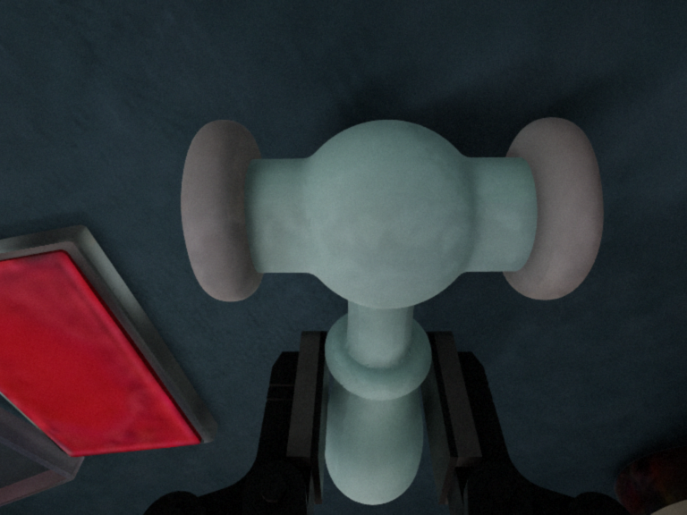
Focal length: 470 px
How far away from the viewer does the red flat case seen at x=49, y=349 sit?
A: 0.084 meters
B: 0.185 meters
B
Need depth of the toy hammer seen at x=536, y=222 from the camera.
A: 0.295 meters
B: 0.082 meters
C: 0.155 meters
B
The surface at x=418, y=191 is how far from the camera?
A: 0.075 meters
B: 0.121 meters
A
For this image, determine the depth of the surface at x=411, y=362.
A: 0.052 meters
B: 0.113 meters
B
